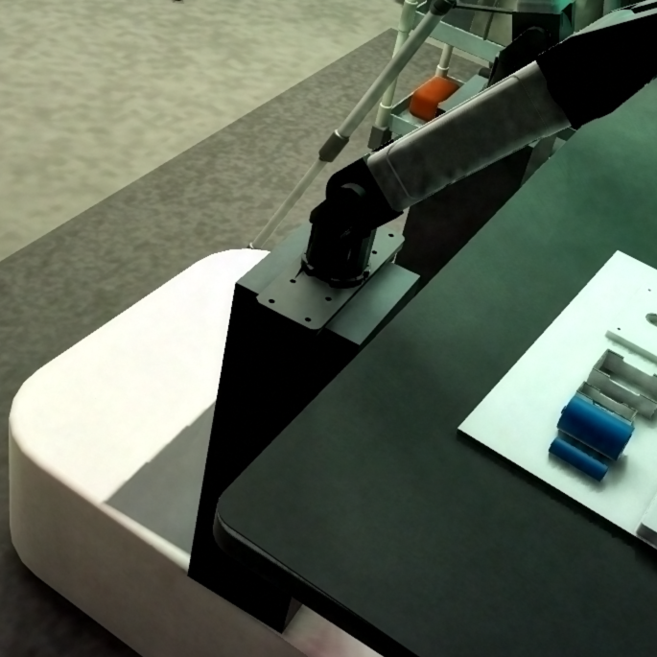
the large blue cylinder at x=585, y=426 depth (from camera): 89 centimetres
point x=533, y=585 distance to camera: 79 centimetres
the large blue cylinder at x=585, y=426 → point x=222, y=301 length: 94 centimetres
